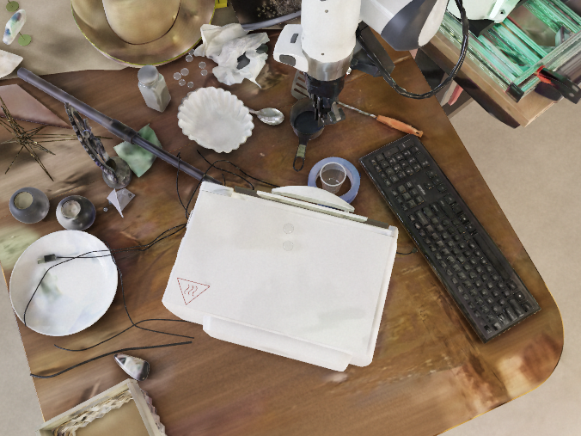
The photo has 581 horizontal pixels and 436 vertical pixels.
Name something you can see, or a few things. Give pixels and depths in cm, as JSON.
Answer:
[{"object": "small square container", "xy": [153, 84], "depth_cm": 112.8}, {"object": "rectangular container", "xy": [118, 433], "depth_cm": 95.8}, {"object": "white crumpled sheet", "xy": [231, 33], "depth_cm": 126.5}, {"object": "white plate", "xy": [55, 306], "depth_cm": 104.5}, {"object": "black keyboard", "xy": [426, 183], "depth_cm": 111.9}, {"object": "white toaster oven", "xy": [225, 279], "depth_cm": 86.2}]

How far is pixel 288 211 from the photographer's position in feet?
2.967

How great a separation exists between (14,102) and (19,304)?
48.2 centimetres

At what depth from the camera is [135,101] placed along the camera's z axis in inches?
48.00

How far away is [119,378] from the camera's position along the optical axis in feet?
3.278

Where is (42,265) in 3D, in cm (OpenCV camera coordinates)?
(-51.2, 9.8, 107.4)

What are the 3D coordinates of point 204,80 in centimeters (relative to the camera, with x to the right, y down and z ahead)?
(-19.9, -31.3, 123.6)

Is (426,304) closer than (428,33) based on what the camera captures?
No

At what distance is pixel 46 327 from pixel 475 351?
2.747 ft

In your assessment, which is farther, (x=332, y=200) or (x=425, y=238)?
(x=425, y=238)

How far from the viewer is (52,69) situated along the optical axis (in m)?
1.251

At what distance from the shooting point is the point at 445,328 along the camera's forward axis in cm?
102.8

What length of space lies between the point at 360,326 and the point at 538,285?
17.49 inches

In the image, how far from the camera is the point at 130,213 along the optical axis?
1.122 metres

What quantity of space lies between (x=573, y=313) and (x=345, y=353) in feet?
4.188

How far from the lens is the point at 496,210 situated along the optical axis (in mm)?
1115

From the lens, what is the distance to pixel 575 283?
1.825m

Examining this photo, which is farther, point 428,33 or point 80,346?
point 80,346
